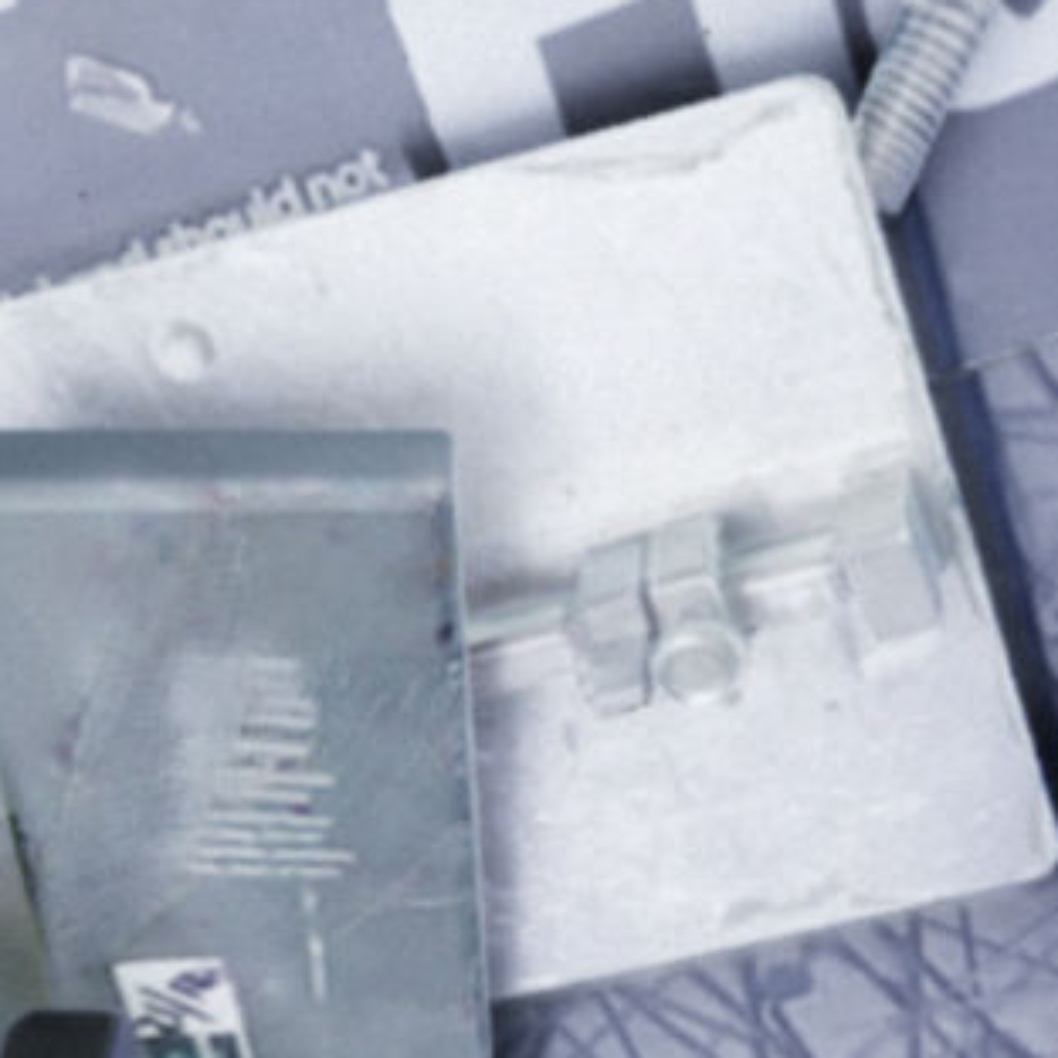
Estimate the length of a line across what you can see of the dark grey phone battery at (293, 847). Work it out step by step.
Real span ≈ 4.1 cm
Edges: (20, 874), (478, 830)
Apparent span = √((478 - 20)² + (874 - 830)²) = 460 px
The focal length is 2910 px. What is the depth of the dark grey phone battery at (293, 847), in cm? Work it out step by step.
Depth = focal length · real span / apparent span = 2910 · 4.1 / 460 = 25.9 cm
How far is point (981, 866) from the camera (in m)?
0.276
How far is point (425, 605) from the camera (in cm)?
23.8
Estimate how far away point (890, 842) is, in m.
0.274
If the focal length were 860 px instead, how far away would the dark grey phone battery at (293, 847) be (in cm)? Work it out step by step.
Depth = focal length · real span / apparent span = 860 · 4.1 / 460 = 7.7 cm
